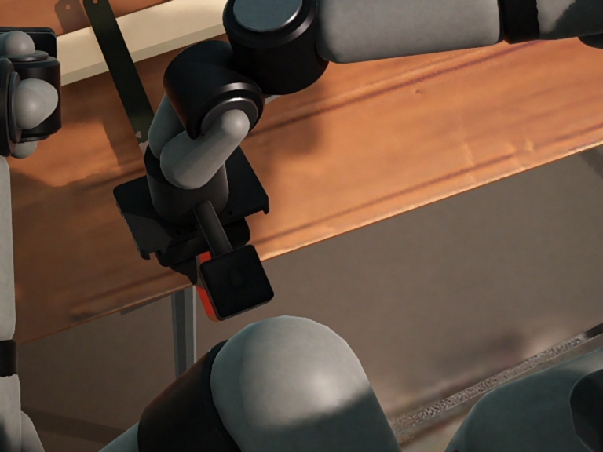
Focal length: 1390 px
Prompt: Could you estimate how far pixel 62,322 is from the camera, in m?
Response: 1.104 m

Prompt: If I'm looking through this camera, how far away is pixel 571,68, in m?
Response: 1.220 m

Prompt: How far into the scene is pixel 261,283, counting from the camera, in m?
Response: 0.968 m

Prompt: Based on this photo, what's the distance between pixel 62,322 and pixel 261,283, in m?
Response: 0.215 m

